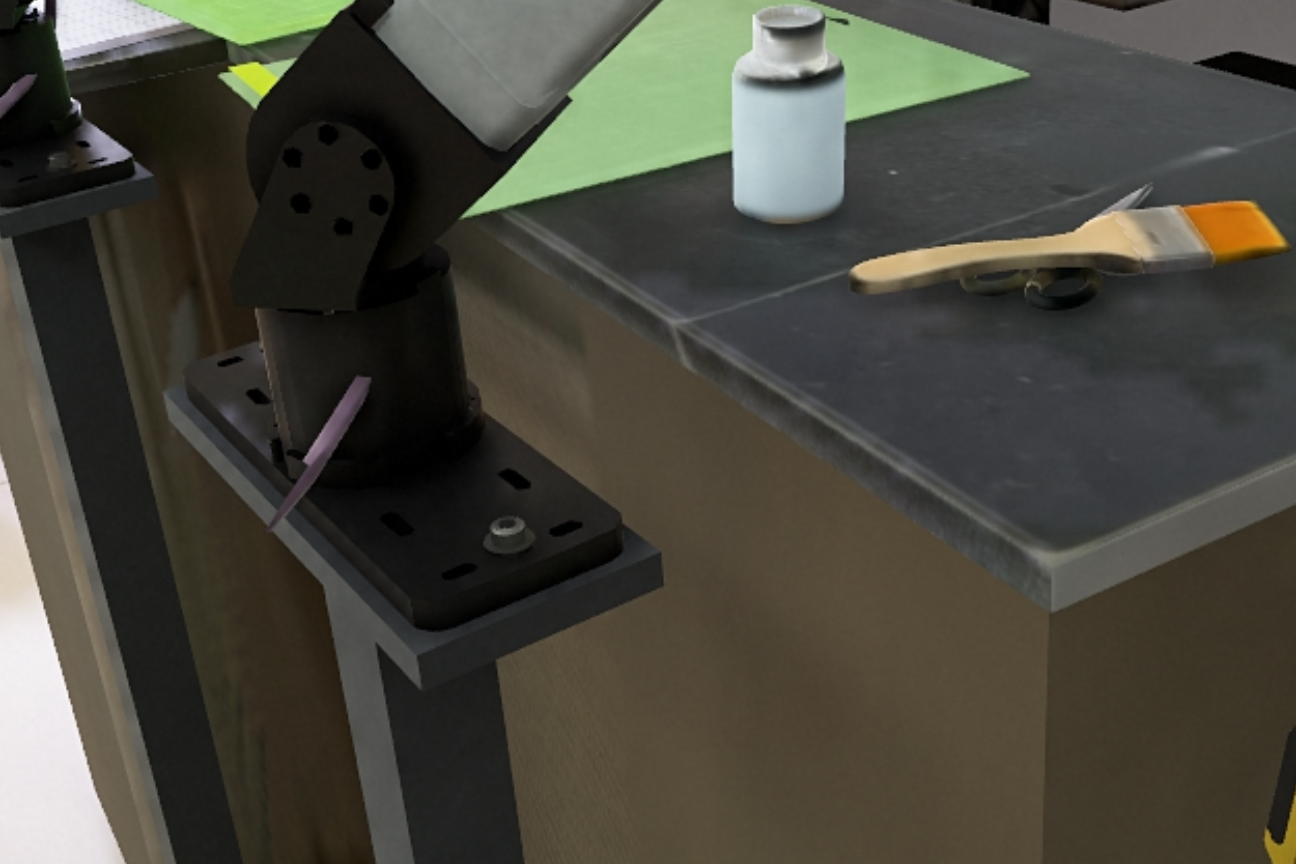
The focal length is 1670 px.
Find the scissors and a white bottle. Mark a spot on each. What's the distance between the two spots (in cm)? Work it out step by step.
Scissors: pixel (1089, 289), depth ≈ 63.1 cm
White bottle: pixel (784, 106), depth ≈ 70.6 cm
Difference across the image ≈ 13.4 cm
Depth difference = 70.6 - 63.1 = 7.5 cm
Total distance = √(difference across the image² + depth difference²) = √(13.4² + 7.5²) = 15.4 cm
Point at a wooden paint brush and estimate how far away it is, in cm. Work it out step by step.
Position in the image: (1201, 243)
Edges: (852, 267), (1276, 229)
Apparent span = √((1276 - 852)² + (267 - 229)²) = 426 px
Real span ≈ 16.1 cm
Depth = focal length · real span / apparent span = 1670 · 16.1 / 426 = 63.1 cm
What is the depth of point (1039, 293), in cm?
63.1
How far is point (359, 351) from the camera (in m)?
0.50
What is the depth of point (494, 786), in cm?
59.5
